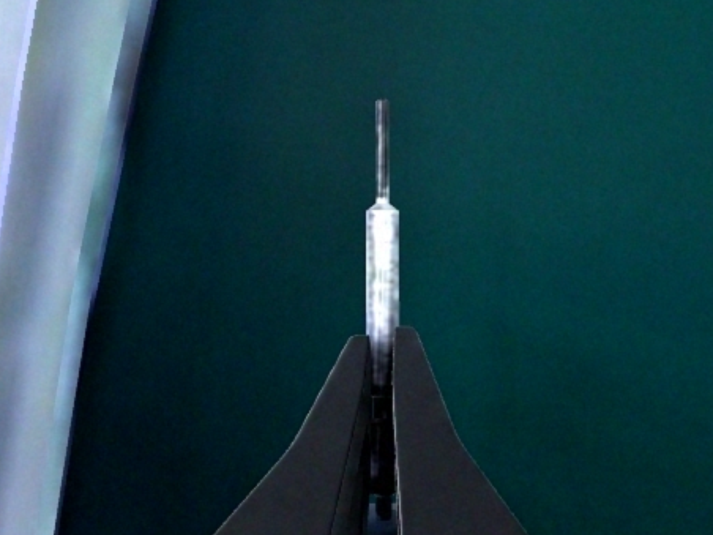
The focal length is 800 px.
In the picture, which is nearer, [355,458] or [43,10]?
[355,458]

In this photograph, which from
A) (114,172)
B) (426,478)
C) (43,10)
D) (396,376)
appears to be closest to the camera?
(426,478)

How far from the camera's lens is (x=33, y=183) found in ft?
0.609

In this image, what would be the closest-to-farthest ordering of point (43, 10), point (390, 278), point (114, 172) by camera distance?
point (390, 278) < point (43, 10) < point (114, 172)

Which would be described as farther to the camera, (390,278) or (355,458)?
(390,278)

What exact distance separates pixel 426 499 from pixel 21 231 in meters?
0.133

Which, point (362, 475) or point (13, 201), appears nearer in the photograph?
point (362, 475)

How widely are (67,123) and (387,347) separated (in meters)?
0.097

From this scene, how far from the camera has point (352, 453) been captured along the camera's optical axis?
0.347 feet

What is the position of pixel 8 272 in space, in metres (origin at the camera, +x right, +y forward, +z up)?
(-0.078, 0.187, -0.001)

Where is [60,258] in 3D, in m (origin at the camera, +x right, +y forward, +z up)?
(-0.070, 0.196, 0.002)

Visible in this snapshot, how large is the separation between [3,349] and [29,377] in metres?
0.011

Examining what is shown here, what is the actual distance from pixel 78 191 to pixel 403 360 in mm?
109

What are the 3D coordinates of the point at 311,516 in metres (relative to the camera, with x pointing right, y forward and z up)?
(-0.005, 0.090, -0.028)

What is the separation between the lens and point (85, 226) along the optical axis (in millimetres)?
198

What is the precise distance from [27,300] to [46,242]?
14mm

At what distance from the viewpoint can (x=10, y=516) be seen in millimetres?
207

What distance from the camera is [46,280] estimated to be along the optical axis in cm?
19.5

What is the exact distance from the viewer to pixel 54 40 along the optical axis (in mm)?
179

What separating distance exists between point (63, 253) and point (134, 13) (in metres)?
0.058

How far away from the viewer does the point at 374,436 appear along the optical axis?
137mm

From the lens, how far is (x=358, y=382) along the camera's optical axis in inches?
4.64

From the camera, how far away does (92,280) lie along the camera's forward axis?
0.658 ft
